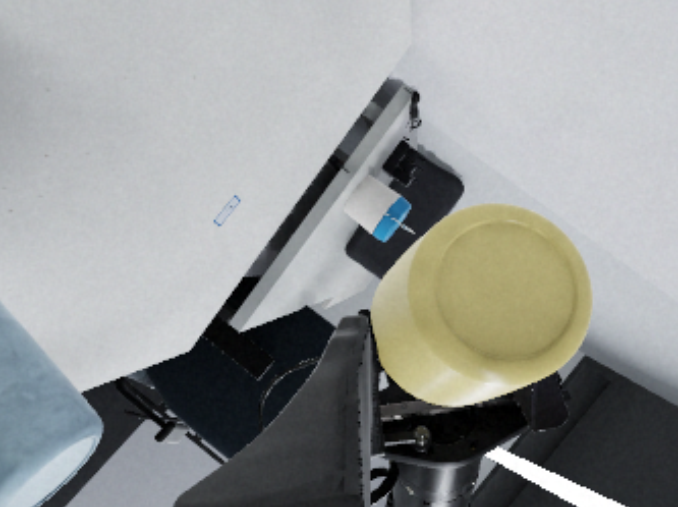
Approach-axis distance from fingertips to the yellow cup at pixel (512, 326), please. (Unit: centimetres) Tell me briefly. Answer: Roughly 1.7cm.
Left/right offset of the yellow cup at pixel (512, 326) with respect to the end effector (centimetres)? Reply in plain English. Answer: Roughly 0.1cm to the left for the yellow cup at pixel (512, 326).
